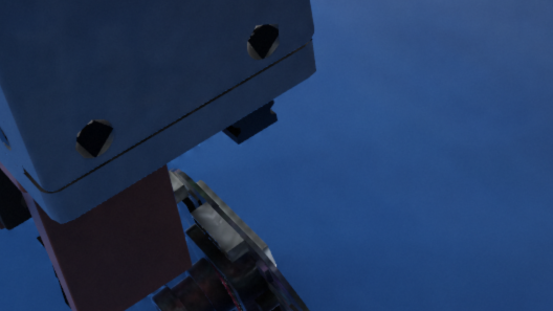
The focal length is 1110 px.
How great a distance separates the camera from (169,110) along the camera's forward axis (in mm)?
144

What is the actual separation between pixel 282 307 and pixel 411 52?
21.3 cm

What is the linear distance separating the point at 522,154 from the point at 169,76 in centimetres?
27.4

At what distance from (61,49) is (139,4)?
0.011m

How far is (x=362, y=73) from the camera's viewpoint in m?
0.435

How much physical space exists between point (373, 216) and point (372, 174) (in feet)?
0.085

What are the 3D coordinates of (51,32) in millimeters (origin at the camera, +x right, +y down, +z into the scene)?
(-26, -14, 127)

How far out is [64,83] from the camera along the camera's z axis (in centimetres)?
13.1

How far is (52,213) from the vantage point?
5.59 inches

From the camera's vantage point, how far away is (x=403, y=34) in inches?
18.76

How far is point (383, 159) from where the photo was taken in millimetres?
377

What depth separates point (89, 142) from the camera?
138mm

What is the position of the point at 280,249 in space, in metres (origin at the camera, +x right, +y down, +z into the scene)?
(0.001, 0.027, 0.321)

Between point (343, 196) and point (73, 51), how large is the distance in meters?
0.228

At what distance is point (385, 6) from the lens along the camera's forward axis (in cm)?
50.1

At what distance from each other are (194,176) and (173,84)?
20.9 centimetres

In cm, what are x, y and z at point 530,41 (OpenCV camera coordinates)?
(11.1, -5.0, 49.0)

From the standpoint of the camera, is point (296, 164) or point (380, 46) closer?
point (296, 164)

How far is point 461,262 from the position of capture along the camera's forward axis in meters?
0.330
